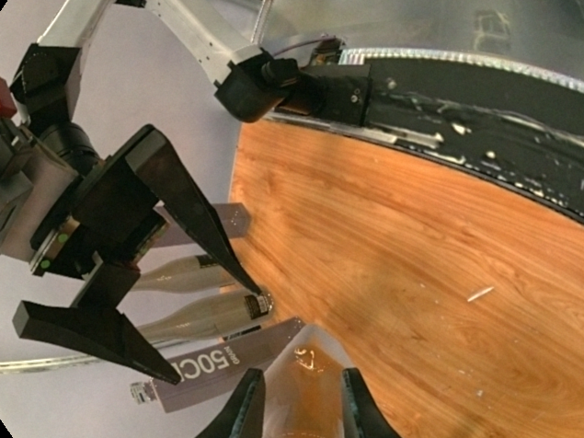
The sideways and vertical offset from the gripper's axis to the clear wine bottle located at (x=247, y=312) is 119 mm left and 146 mm down.
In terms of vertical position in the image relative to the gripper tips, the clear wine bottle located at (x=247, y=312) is further up.
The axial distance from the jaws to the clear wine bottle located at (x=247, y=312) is 349 mm.
